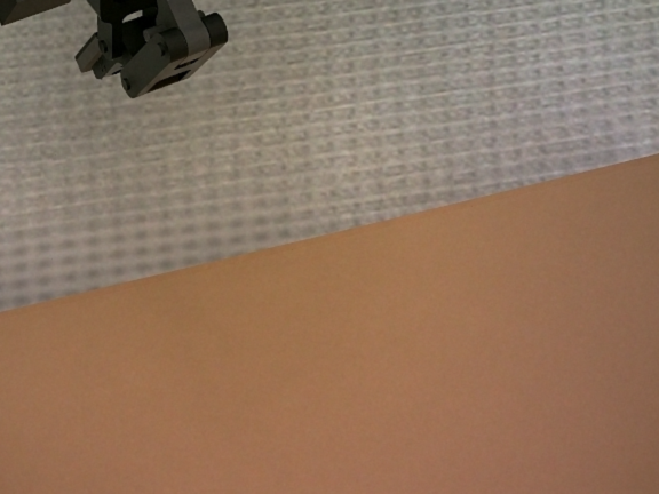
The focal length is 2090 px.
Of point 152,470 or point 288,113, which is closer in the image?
point 152,470

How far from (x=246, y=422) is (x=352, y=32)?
254mm

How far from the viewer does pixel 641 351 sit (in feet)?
2.796

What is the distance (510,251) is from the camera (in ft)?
2.823

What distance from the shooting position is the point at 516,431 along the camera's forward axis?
2.754 feet

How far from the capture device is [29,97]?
994 millimetres

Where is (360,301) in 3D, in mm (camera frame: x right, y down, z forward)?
(13, 22, 850)

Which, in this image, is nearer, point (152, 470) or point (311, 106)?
point (152, 470)

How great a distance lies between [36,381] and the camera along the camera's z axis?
833 millimetres

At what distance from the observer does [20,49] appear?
1000 millimetres

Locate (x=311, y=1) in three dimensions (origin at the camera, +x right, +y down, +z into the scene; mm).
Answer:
(-9, -119, 1017)

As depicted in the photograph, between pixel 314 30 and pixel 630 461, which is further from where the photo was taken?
pixel 314 30

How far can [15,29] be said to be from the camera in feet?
3.290

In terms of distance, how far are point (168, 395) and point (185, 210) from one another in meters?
0.167

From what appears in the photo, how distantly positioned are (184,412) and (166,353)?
25 mm

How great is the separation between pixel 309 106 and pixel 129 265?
0.381ft

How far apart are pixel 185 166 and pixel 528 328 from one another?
215 millimetres

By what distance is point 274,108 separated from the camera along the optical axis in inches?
39.39

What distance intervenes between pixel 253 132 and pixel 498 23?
13.2 centimetres

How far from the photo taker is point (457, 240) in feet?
2.823

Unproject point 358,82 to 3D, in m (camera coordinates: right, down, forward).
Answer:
(0.014, -0.079, 1.007)
